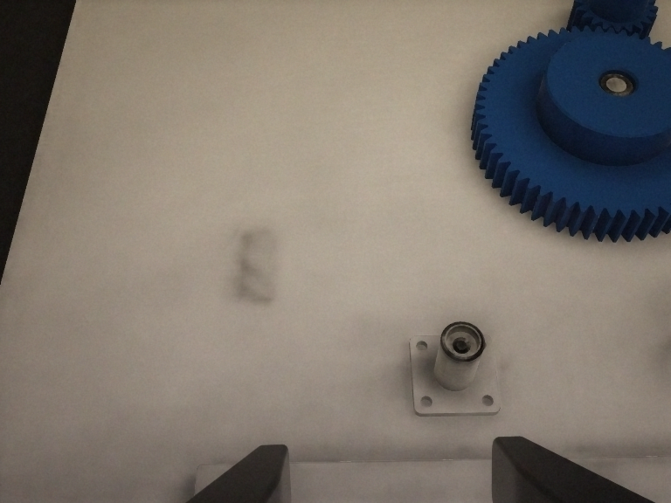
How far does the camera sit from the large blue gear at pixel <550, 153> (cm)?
~17.4 centimeters
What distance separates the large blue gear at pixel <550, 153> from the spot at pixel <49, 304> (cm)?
~12.0 centimeters
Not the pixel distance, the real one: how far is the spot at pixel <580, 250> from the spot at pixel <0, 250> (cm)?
~14.0 centimeters
